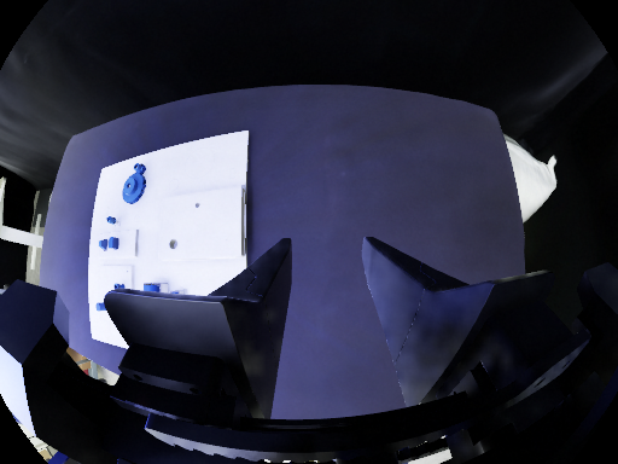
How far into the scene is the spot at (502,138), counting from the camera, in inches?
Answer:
14.1 inches
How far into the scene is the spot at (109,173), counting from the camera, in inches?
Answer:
15.7 inches
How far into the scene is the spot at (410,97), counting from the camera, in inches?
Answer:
15.2 inches
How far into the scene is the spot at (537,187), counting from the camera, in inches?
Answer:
20.7 inches
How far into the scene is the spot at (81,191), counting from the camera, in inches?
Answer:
16.0 inches
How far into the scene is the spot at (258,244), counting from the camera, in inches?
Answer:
13.7 inches
